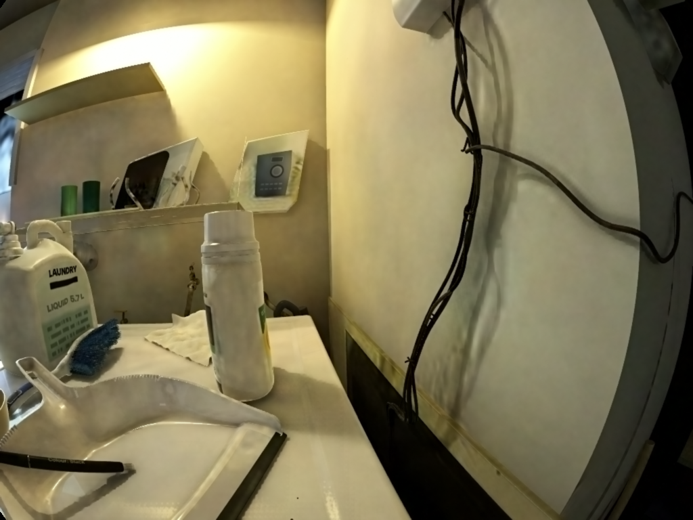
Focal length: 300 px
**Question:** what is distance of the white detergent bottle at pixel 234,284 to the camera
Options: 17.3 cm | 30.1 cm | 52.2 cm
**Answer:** 30.1 cm

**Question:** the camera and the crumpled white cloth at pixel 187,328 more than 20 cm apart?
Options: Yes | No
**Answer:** Yes

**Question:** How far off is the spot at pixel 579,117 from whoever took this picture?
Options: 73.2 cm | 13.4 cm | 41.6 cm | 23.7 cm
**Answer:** 13.4 cm

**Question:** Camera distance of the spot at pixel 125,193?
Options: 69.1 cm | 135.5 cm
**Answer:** 69.1 cm

